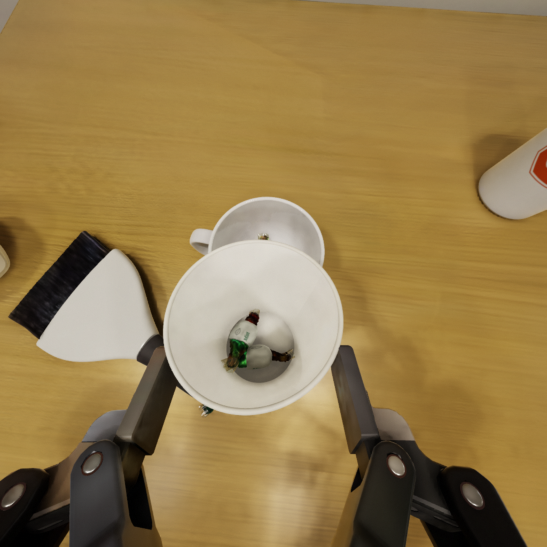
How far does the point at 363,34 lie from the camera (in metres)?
0.409

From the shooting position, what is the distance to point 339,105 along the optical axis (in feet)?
1.217

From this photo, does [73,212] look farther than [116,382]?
Yes

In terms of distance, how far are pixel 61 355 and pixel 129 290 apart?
0.343ft

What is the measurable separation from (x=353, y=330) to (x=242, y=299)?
17.7cm

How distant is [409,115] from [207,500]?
0.623 metres

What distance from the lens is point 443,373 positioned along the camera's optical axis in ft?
0.894

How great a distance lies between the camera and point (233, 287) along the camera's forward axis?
0.160 m

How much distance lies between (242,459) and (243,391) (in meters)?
0.190

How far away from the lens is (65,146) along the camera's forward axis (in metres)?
0.356

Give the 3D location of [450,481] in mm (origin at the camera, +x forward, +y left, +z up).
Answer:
(62, -51, -60)

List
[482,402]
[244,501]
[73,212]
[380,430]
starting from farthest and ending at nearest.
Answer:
[73,212]
[482,402]
[244,501]
[380,430]

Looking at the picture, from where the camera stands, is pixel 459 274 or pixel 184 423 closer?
pixel 184 423

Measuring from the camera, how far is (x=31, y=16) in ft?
1.402

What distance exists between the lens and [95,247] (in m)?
0.292

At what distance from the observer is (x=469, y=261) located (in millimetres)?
306

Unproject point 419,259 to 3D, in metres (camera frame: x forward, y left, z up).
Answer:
(0.307, -0.208, 0.020)
